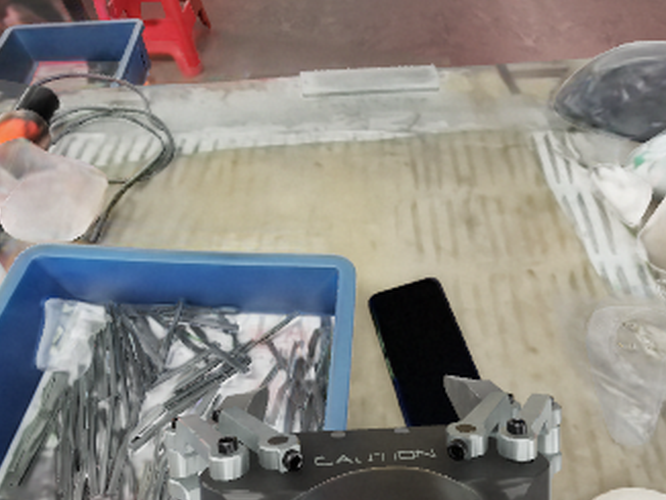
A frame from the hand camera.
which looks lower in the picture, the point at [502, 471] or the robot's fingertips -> The point at [502, 471] is lower in the picture.
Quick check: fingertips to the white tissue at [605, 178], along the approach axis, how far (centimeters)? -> Close to 27 centimeters.
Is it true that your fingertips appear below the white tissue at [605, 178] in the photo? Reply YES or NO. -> YES.
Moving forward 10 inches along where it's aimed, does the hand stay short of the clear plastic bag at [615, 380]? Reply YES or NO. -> NO
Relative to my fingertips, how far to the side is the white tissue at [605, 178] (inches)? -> It's 12 inches to the right.
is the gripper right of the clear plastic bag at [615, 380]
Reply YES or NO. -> NO
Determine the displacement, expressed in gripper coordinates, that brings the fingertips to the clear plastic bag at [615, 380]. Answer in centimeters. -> The gripper should go 22 centimeters to the right, 4 centimeters down and 12 centimeters forward.
